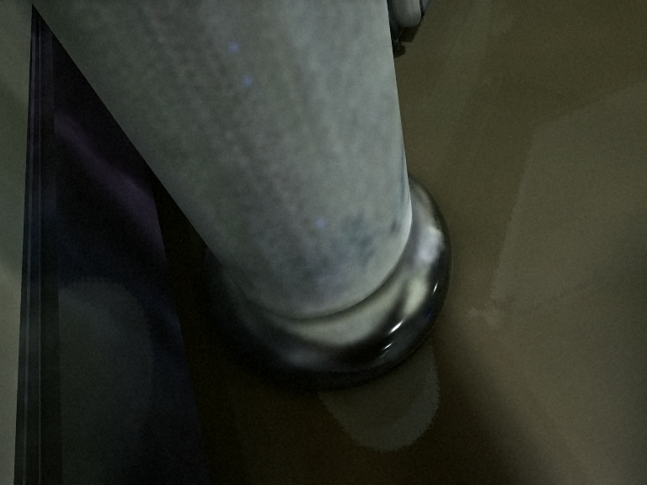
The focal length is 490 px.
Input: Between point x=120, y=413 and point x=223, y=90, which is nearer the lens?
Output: Point x=223, y=90.
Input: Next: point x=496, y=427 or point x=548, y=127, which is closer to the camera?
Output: Point x=496, y=427.
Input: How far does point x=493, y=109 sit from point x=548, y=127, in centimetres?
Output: About 4.4 centimetres.
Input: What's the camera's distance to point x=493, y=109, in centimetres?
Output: About 37.6 centimetres.
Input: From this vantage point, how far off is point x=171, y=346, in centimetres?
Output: About 30.3 centimetres.
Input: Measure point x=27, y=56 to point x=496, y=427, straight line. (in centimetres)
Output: About 38.0 centimetres.
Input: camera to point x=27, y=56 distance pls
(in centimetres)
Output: About 34.6 centimetres.
